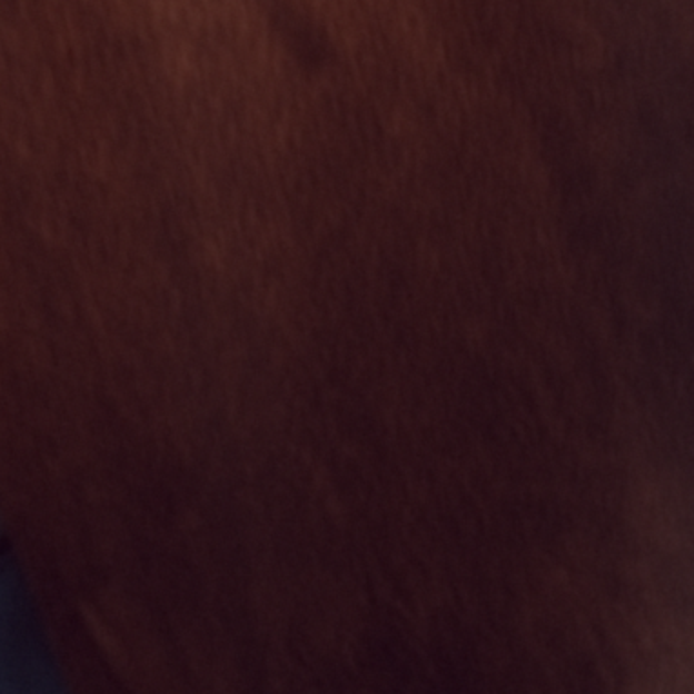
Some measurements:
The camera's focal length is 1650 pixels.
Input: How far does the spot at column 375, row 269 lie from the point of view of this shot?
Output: Around 0.139 m.
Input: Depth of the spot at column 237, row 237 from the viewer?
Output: Around 0.138 m.
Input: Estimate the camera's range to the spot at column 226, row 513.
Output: Around 0.145 m.
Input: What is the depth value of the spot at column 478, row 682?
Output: Around 0.150 m.
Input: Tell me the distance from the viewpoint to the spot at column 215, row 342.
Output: Around 0.140 m.
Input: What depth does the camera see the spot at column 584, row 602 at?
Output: Around 0.149 m.
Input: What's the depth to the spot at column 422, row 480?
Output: Around 0.144 m.
